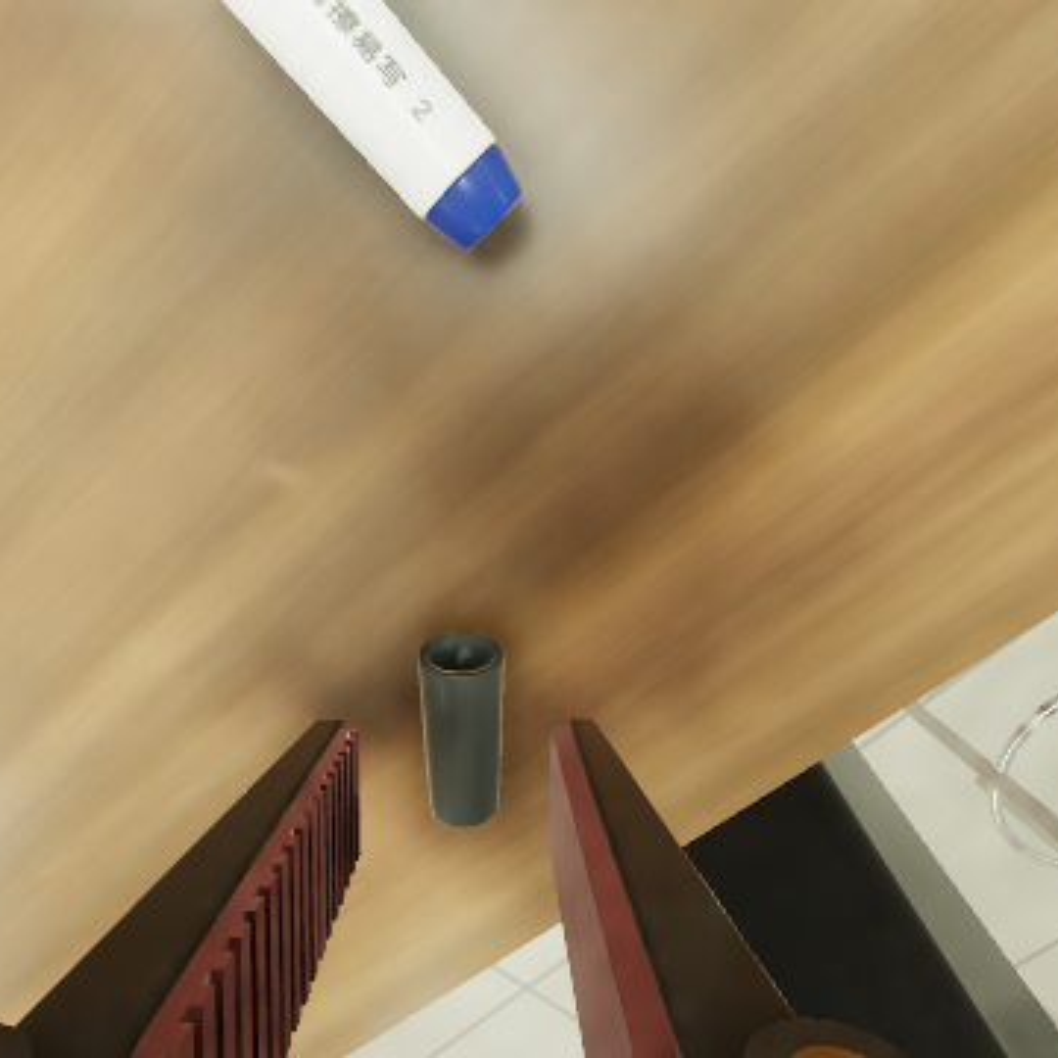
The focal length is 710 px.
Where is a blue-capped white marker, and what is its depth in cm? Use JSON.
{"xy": [477, 186], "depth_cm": 10.2}
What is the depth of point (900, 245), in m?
0.119
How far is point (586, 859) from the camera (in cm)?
7.5
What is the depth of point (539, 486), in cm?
13.6
